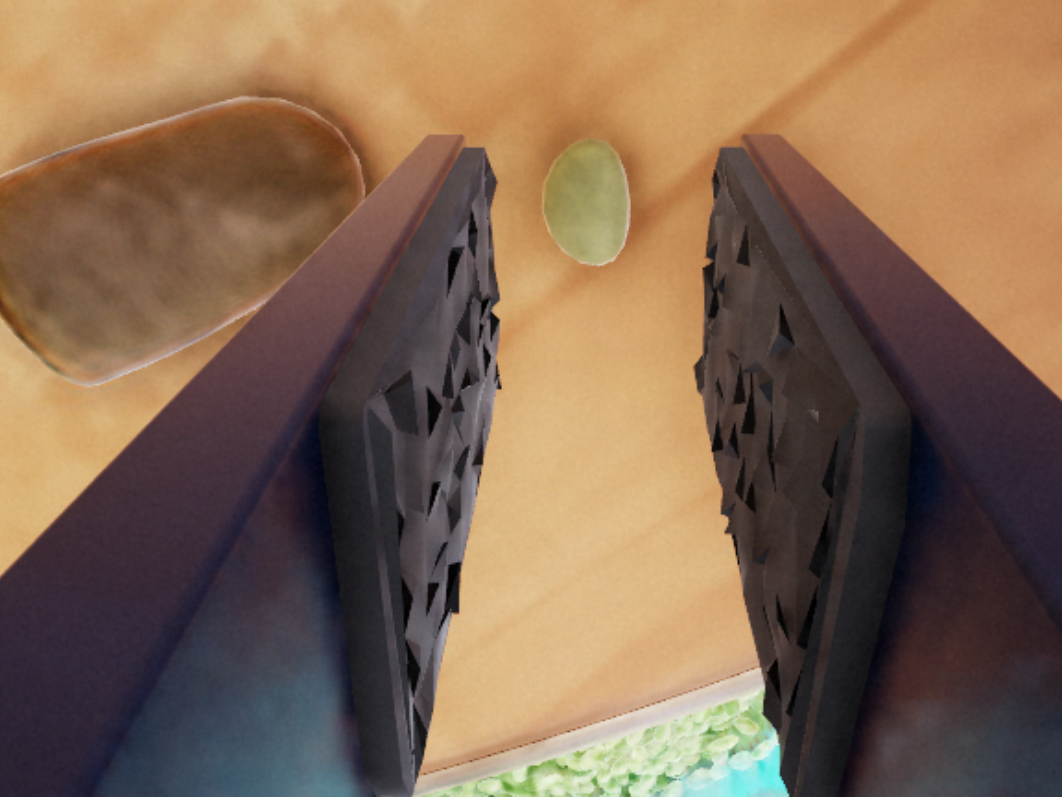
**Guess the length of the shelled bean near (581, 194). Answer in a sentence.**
The longest visible dimension of the shelled bean near (581, 194) is 0.013 m.

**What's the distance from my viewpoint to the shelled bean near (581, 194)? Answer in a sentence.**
Along the camera's viewing axis, the shelled bean near (581, 194) is 0.096 m out.

